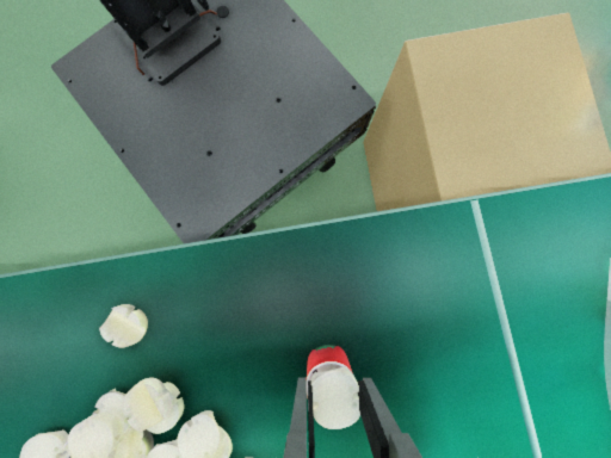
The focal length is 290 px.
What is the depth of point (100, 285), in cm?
20.3
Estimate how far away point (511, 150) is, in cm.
50.9
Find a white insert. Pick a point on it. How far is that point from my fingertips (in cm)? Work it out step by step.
Where the fingertips would meet: pixel (334, 391), depth ≈ 14.5 cm
White insert: pixel (339, 383), depth ≈ 14.0 cm
Ahead = object depth - fingertip depth = 14.0 - 14.5 = -0.5 cm
Right of the fingertips ≈ 0.2 cm
Down from the fingertips ≈ -0.7 cm
Total distance = √(ahead² + right² + down²) = √((-0.5)² + 0.2² + (-0.7)²) = 0.9 cm
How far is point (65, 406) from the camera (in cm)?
19.5
